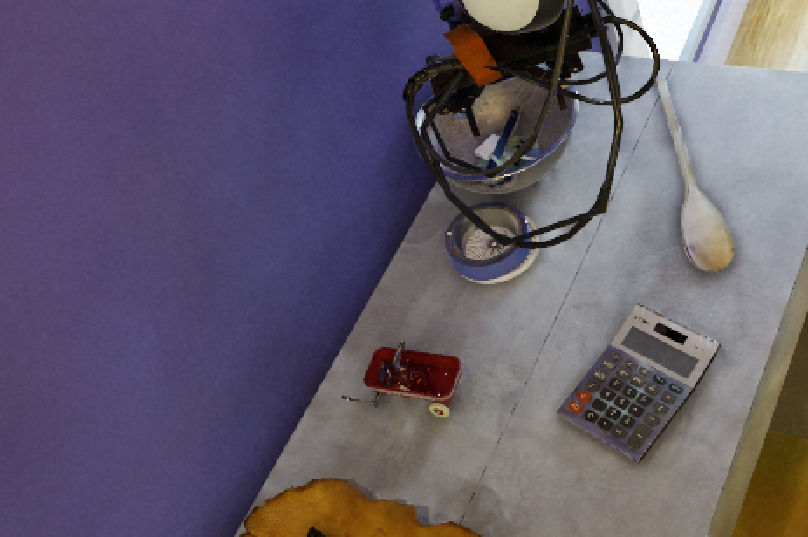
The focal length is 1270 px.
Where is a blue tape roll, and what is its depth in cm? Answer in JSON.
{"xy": [463, 229], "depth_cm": 146.0}
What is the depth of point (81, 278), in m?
1.09
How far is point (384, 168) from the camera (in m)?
1.51
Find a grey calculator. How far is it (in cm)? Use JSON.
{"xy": [620, 414], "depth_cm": 123.5}
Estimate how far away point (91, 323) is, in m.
1.11
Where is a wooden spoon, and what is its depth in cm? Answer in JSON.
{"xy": [705, 243], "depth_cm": 135.3}
